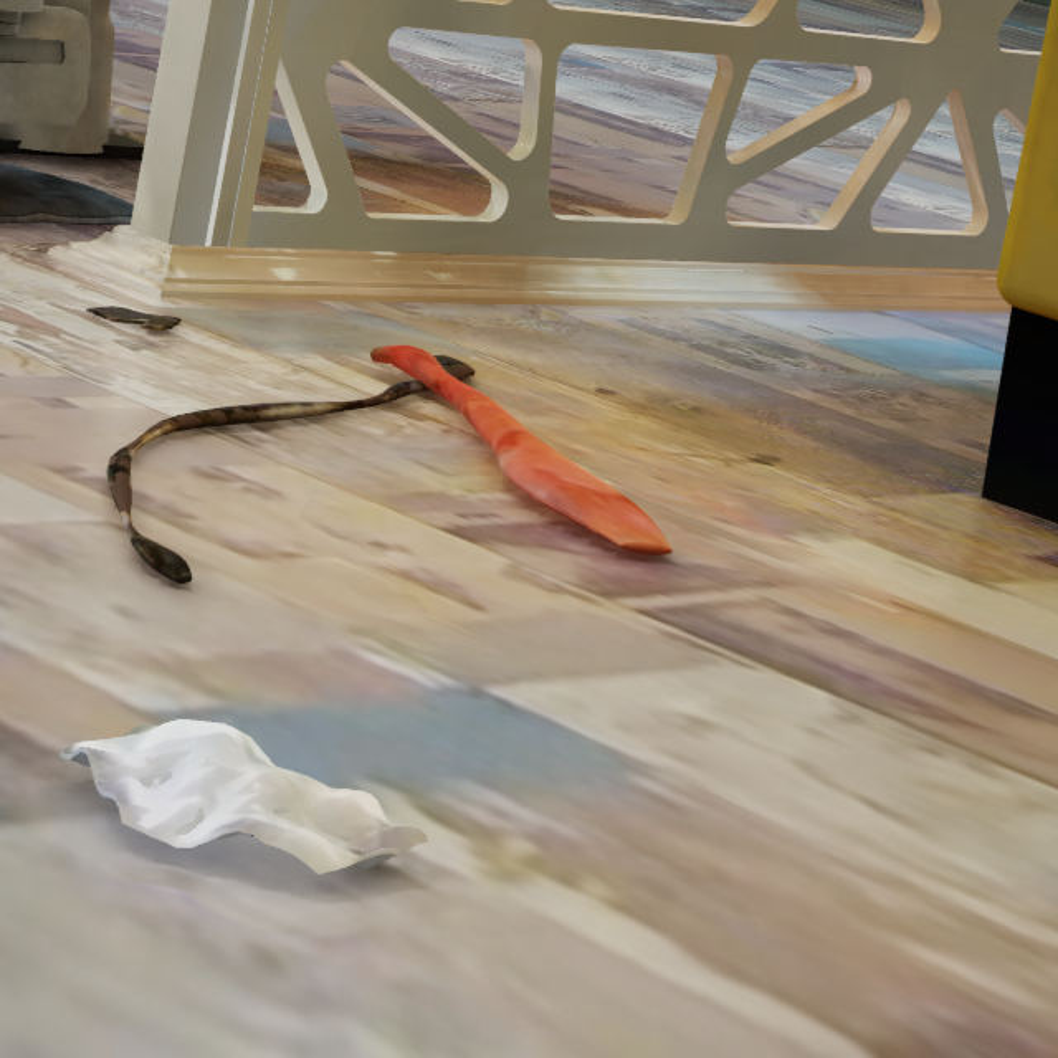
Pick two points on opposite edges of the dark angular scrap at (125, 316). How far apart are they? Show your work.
Physical span ≈ 4.9 cm
Edges: (86, 309), (174, 325)
Span in the image = √((174 - 86)² + (325 - 309)²) = 89 px
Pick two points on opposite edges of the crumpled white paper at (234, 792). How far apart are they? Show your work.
Physical span ≈ 10.7 cm
Edges: (72, 762), (386, 820)
Span in the image = √((386 - 72)² + (820 - 762)²) = 319 px
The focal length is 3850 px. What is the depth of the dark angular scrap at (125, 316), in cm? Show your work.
Depth = focal length × physical span / span in the image = 3850 × 4.9 / 89 = 212.0 cm
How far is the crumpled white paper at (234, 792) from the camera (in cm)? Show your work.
Depth = focal length × physical span / span in the image = 3850 × 10.7 / 319 = 129.1 cm
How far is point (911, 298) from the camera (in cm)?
273.8
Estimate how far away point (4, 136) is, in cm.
262.1
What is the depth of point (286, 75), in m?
2.291
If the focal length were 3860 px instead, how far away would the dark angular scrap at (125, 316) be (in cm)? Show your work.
Depth = focal length × physical span / span in the image = 3860 × 4.9 / 89 = 212.5 cm
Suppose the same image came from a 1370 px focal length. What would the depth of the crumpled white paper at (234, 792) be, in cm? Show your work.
Depth = focal length × physical span / span in the image = 1370 × 10.7 / 319 = 46.0 cm
